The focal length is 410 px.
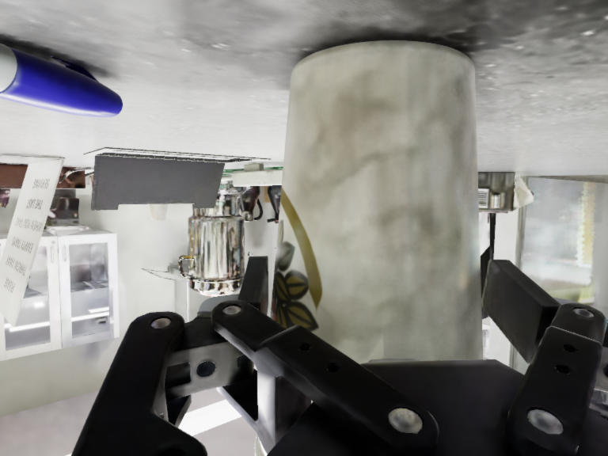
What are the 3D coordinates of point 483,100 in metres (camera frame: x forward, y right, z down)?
(0.206, 0.090, -0.063)

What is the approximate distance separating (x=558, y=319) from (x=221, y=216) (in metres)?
1.439

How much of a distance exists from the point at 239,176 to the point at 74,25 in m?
0.590

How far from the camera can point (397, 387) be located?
9.1 cm

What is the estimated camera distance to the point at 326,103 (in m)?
0.128

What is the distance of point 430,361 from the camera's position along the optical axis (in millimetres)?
100

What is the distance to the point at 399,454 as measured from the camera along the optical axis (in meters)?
0.070

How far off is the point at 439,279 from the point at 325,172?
0.047 meters

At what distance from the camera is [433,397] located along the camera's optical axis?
0.089m

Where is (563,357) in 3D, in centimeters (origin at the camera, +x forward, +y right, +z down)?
(9.2, 5.8, 2.9)

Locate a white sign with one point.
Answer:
(22, 221)

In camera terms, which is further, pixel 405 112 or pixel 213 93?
pixel 213 93

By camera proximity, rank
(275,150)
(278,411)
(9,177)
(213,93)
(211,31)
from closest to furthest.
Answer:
(278,411)
(211,31)
(213,93)
(275,150)
(9,177)

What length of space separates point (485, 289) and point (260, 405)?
0.105m

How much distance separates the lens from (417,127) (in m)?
0.121

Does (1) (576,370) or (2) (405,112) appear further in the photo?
(2) (405,112)

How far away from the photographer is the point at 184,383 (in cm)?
11.1

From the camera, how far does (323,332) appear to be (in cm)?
12.8
